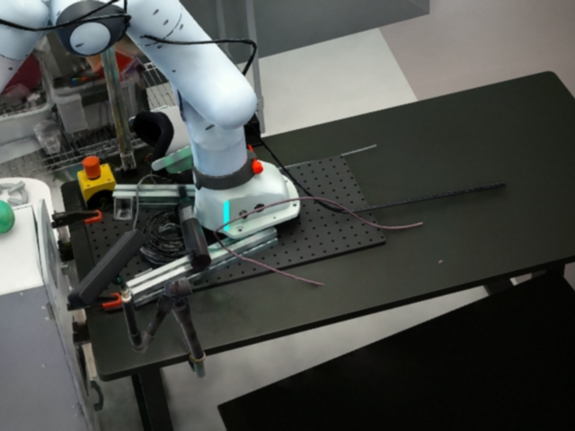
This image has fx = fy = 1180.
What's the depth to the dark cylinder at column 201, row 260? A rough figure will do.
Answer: Looks like 2.4m.
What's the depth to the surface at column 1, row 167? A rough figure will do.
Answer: Looks like 3.9m.
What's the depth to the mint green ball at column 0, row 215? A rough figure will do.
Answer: Looks like 2.4m.
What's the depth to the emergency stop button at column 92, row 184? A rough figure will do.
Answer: Looks like 2.6m.
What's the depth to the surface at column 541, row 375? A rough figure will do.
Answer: Looks like 2.2m.
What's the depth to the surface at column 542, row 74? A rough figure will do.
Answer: Looks like 2.9m.
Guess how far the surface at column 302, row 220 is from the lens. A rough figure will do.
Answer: The depth is 2.5m.
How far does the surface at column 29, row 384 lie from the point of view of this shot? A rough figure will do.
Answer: It's roughly 2.5m from the lens.
